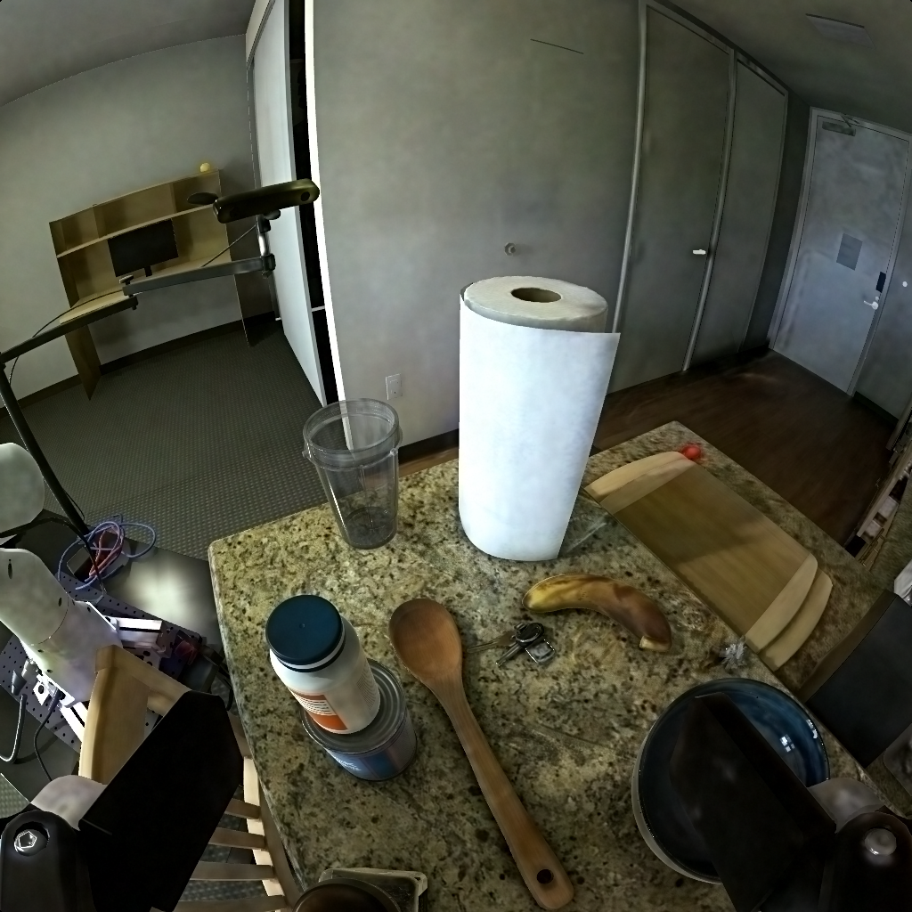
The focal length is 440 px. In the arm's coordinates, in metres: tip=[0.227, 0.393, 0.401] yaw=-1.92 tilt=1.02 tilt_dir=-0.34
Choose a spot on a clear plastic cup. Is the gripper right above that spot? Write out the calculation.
Clear plastic cup: at (354, 475)
Spot straight below the gripper: (456, 826)
Offset right in the picture ≈ -0.101 m
Offset up in the picture ≈ 0.295 m
Picture right, in the arm's axes = (cos(yaw), sin(yaw)) = (cos(-1.92), sin(-1.92)) = (-0.342, -0.940)
Picture up, in the arm's axes = (-sin(yaw), cos(yaw)) = (0.940, -0.342)
Move = offset right × picture right + offset up × picture up = -0.101 × (-0.342, -0.940) + 0.295 × (0.940, -0.342) = (0.312, -0.006) m
Target = tip + move = (0.227, 0.393) + (0.312, -0.006) = (0.539, 0.387) m
Length of the move = √(0.312² + (-0.006)²) = 0.312 m
Lined up (within 0.02 m)? 0.312 ≥ 0.02, so no
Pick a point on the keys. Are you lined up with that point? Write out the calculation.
Keys: at (544, 654)
Spot straight below the gripper: (456, 826)
Offset right in the picture ≈ 0.087 m
Offset up in the picture ≈ 0.168 m
Picture right, in the arm's axes = (cos(yaw), sin(yaw)) = (cos(-1.92), sin(-1.92)) = (-0.342, -0.940)
Picture up, in the arm's axes = (-sin(yaw), cos(yaw)) = (0.940, -0.342)
Move = offset right × picture right + offset up × picture up = 0.087 × (-0.342, -0.940) + 0.168 × (0.940, -0.342) = (0.128, -0.139) m
Target = tip + move = (0.227, 0.393) + (0.128, -0.139) = (0.355, 0.254) m
Length of the move = √(0.128² + (-0.139)²) = 0.189 m
Lined up (within 0.02 m)? 0.189 ≥ 0.02, so no
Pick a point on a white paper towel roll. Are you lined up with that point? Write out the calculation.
White paper towel roll: at (511, 479)
Spot straight below the gripper: (456, 826)
Offset right in the picture ≈ 0.053 m
Offset up in the picture ≈ 0.294 m
Picture right, in the arm's axes = (cos(yaw), sin(yaw)) = (cos(-1.92), sin(-1.92)) = (-0.342, -0.940)
Picture up, in the arm's axes = (-sin(yaw), cos(yaw)) = (0.940, -0.342)
Move = offset right × picture right + offset up × picture up = 0.053 × (-0.342, -0.940) + 0.294 × (0.940, -0.342) = (0.258, -0.150) m
Target = tip + move = (0.227, 0.393) + (0.258, -0.150) = (0.485, 0.243) m
Length of the move = √(0.258² + (-0.150)²) = 0.298 m
Lined up (within 0.02 m)? 0.298 ≥ 0.02, so no
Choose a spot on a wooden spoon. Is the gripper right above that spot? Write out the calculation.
Wooden spoon: at (432, 647)
Spot straight below the gripper: (456, 826)
Offset right in the picture ≈ -0.024 m
Offset up in the picture ≈ 0.175 m
Picture right, in the arm's axes = (cos(yaw), sin(yaw)) = (cos(-1.92), sin(-1.92)) = (-0.342, -0.940)
Picture up, in the arm's axes = (-sin(yaw), cos(yaw)) = (0.940, -0.342)
Move = offset right × picture right + offset up × picture up = -0.024 × (-0.342, -0.940) + 0.175 × (0.940, -0.342) = (0.173, -0.037) m
Target = tip + move = (0.227, 0.393) + (0.173, -0.037) = (0.400, 0.356) m
Length of the move = √(0.173² + (-0.037)²) = 0.177 m
Lined up (within 0.02 m)? 0.177 ≥ 0.02, so no
